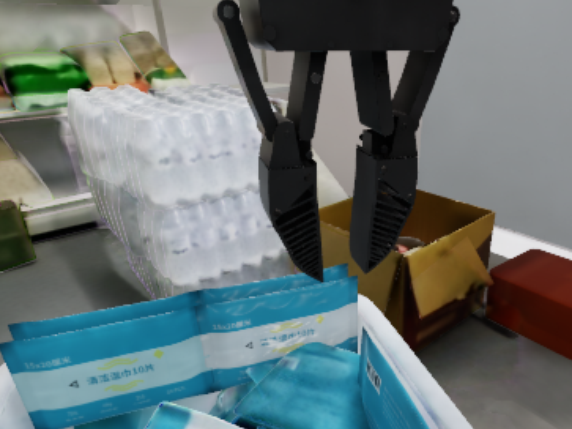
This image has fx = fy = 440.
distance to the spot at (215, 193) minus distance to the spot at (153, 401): 80.6 centimeters
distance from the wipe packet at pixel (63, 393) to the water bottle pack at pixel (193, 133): 83.3 centimeters
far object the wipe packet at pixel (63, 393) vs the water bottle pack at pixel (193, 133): The water bottle pack
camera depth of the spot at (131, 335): 32.8 centimeters
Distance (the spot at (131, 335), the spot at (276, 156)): 20.5 centimeters
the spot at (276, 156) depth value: 19.6 centimeters
